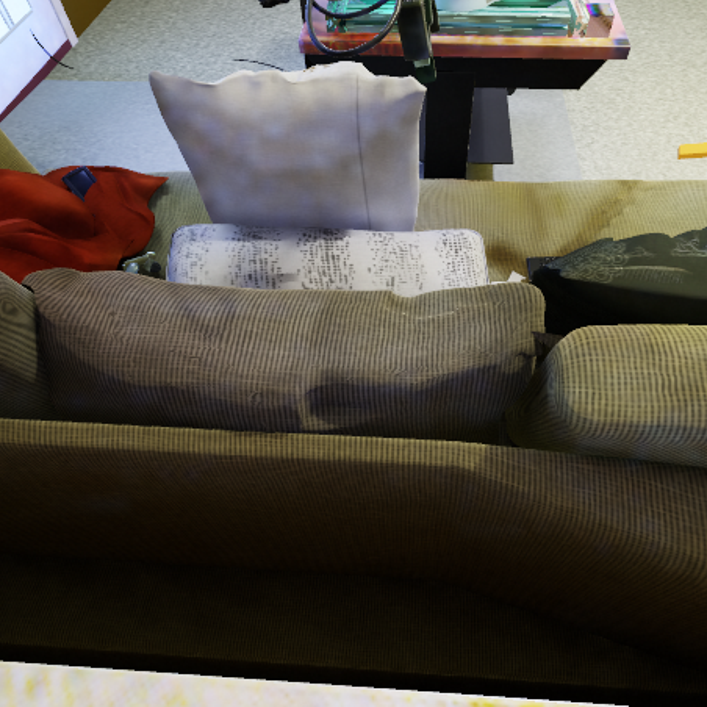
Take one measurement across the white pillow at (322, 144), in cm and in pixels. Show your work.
Physical size ~ 38.6 cm
Endpoints: (173, 137), (418, 149)
Size in the image = sqrt((418 - 173)**2 + (149 - 137)**2) = 245 px
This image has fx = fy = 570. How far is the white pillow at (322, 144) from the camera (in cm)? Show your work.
Distance from the camera = focal length * physical size / size in the image = 570 * 38.6 / 245 = 89.8 cm
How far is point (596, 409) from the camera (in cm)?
45.5
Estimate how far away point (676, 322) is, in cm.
66.4
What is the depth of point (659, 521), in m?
0.52
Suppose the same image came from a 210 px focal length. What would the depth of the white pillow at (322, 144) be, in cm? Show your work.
Distance from the camera = focal length * physical size / size in the image = 210 * 38.6 / 245 = 33.1 cm
